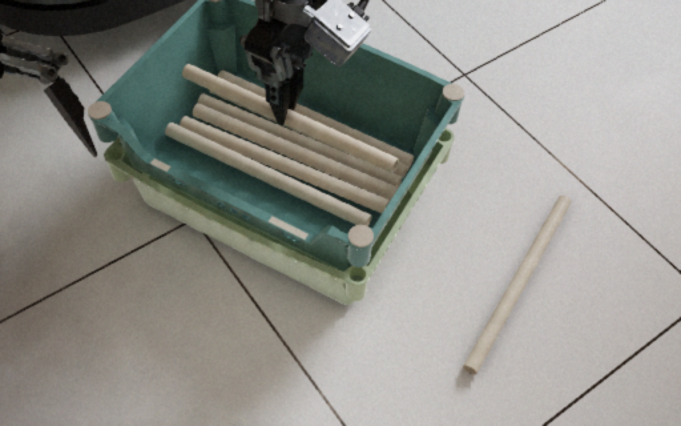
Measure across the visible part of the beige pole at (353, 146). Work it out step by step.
Physical span ≈ 12.4 cm
Edges: (286, 116), (396, 166)
Apparent span = sqrt((396 - 286)^2 + (166 - 116)^2) = 121 px
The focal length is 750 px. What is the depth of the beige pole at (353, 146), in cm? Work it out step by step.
Depth = focal length * physical span / apparent span = 750 * 12.4 / 121 = 76.9 cm
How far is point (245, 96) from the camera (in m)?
0.77
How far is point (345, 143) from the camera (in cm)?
73.3
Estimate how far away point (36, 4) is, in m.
0.90
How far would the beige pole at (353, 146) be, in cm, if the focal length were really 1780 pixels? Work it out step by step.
Depth = focal length * physical span / apparent span = 1780 * 12.4 / 121 = 182.4 cm
